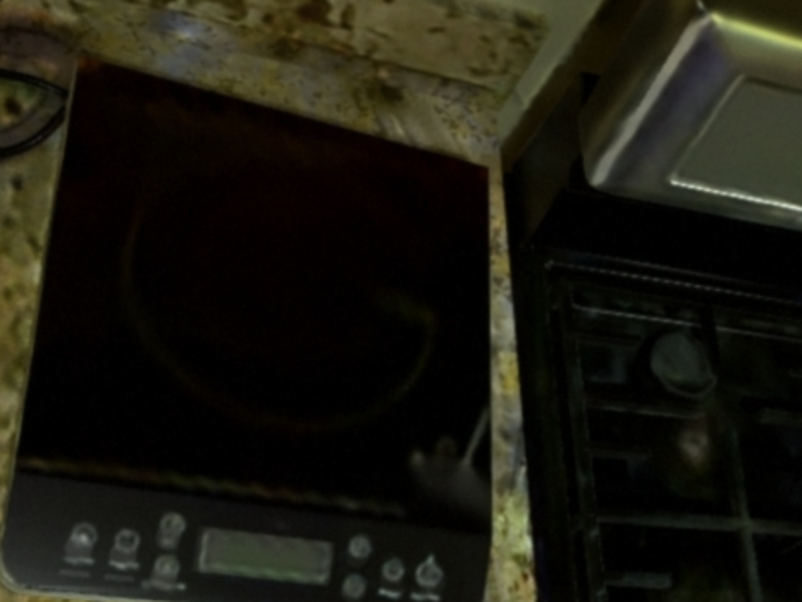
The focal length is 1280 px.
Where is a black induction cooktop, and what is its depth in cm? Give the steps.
Position in the image: (198, 288)
Endpoints: (32, 321), (491, 394)
Apparent size = √((491 − 32)² + (394 − 321)²) = 465 px
Real size ≈ 29.0 cm
Distance from the camera = focal length × real size ÷ apparent size = 1280 × 29.0 ÷ 465 = 79.8 cm
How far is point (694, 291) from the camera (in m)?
1.08
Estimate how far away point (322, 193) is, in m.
0.88
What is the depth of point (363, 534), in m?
0.80
